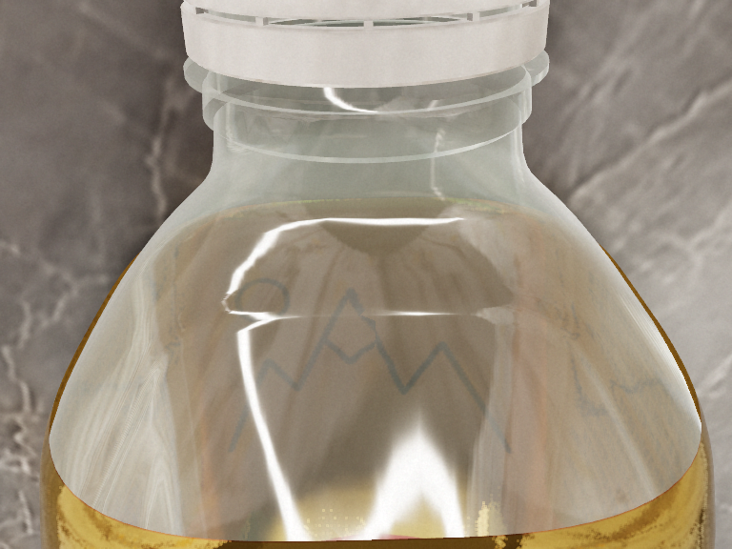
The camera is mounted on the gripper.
the point at (17,16) depth value: 3.7 inches
measured distance the point at (30,246) to the point at (184,123): 1.2 inches
the point at (85,70) camera range: 3.8 inches
the point at (30,246) z-depth: 4.3 inches
measured depth of the point at (719,205): 4.2 inches
sensor-to-point at (646,162) distance: 4.1 inches
the point at (73,215) depth value: 4.2 inches
